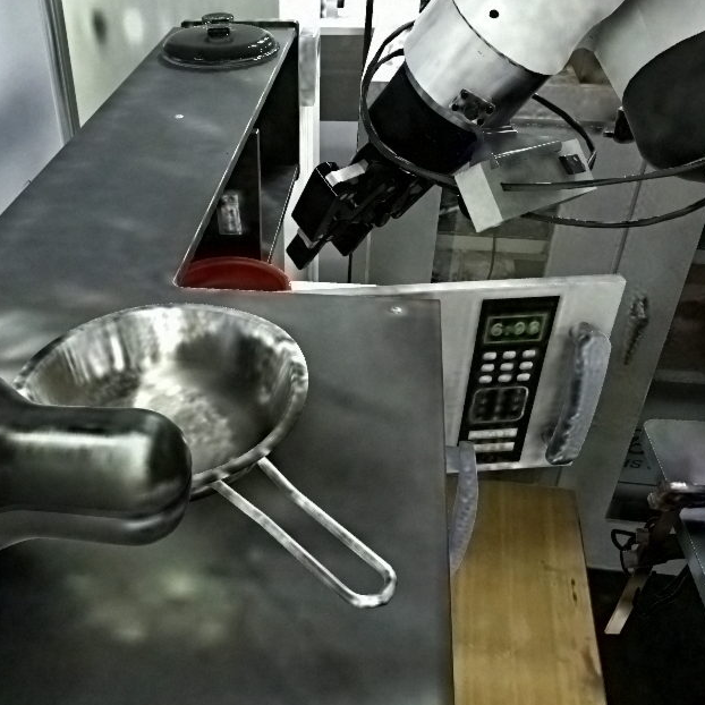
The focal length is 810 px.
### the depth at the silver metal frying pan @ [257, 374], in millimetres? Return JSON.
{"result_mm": 373}

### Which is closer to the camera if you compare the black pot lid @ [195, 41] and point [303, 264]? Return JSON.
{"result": "point [303, 264]"}

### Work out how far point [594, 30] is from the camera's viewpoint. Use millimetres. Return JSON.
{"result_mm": 522}

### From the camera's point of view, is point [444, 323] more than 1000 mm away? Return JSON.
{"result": false}

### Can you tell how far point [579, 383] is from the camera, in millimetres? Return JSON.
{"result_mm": 505}

